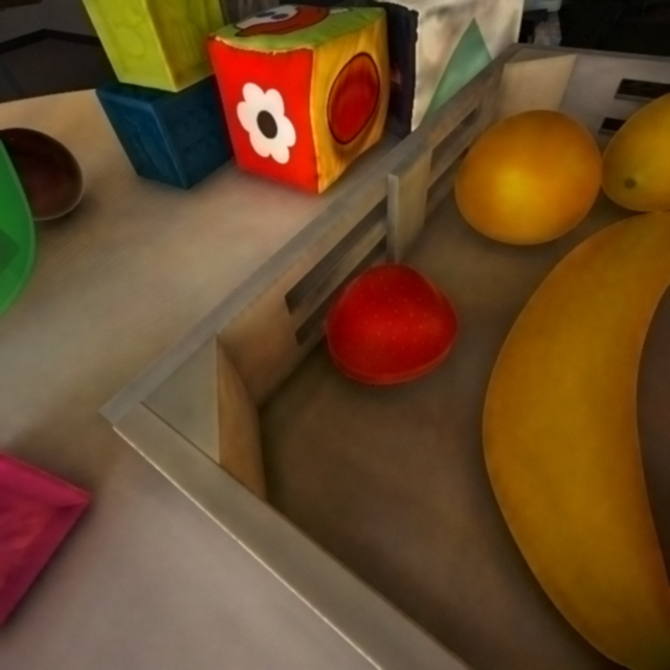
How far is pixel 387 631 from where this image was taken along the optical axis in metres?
0.07

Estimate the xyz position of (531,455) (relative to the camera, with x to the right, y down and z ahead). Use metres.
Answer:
(0.052, 0.032, 0.100)

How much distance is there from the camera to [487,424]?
0.12 meters

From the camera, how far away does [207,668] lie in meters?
0.11

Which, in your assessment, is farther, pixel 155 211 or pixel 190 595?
pixel 155 211

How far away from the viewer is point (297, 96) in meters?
0.20

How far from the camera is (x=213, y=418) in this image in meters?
0.09

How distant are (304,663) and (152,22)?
0.28m

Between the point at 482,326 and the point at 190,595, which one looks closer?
the point at 190,595

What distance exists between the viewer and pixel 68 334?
0.19 metres

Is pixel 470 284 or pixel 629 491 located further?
pixel 470 284

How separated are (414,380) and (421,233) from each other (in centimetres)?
9.0

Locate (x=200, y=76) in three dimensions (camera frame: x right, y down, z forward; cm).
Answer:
(-8.3, -15.9, 23.3)

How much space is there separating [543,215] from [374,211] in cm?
7.2

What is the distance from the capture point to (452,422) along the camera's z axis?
13.9cm

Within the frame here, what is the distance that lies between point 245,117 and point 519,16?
0.592 feet

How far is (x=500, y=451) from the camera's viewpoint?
0.11 m
